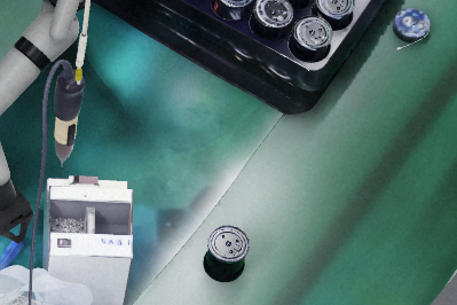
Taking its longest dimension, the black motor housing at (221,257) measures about 0.1m.
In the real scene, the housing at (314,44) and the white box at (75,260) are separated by 0.6m, point to point.
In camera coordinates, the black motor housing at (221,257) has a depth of 4.4m.
